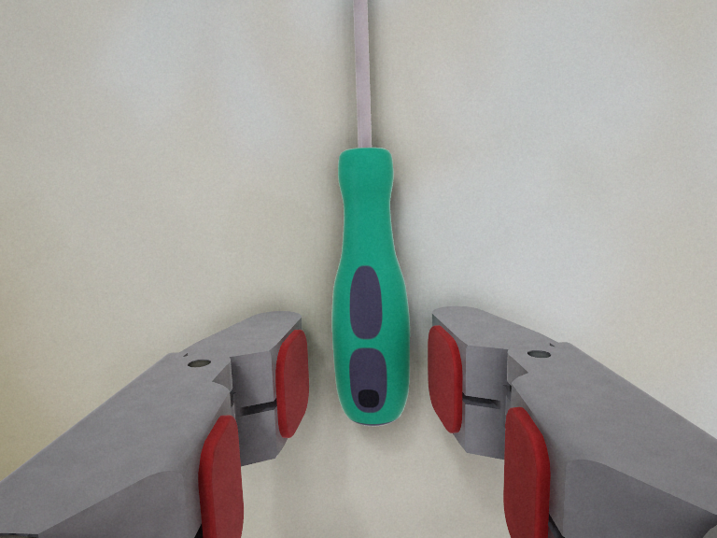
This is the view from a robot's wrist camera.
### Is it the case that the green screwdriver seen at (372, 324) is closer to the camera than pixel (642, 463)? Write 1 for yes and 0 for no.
0

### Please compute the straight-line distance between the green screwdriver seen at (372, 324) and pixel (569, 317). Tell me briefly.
The distance from the green screwdriver seen at (372, 324) to pixel (569, 317) is 8.8cm.

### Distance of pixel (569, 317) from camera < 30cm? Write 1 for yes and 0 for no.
1

